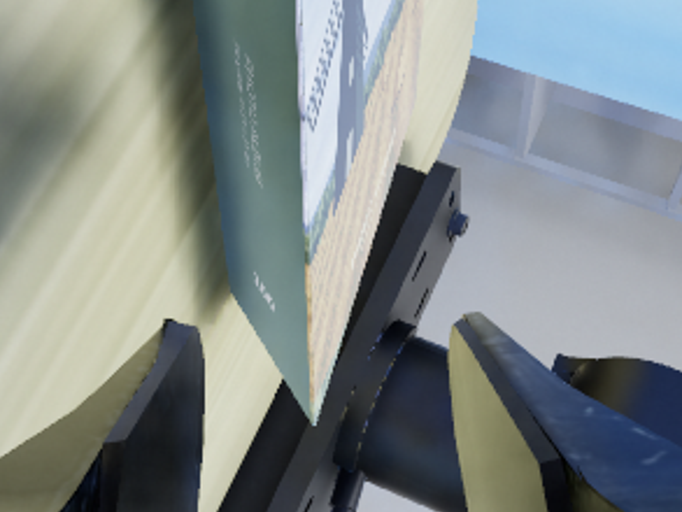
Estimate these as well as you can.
[INFO] nearer to lens (the landscape photo album @ (292, 166) / pixel (385, 466)): The landscape photo album @ (292, 166)
[INFO] est. distance the landscape photo album @ (292, 166) to pixel (645, 77): 0.35 m
[INFO] distance camera to pixel (266, 43): 0.17 m
[INFO] Euclidean pixel (422, 373)–pixel (324, 436): 0.04 m
[INFO] pixel (422, 373) camera depth: 0.36 m
[INFO] pixel (641, 408) z-depth: 0.32 m
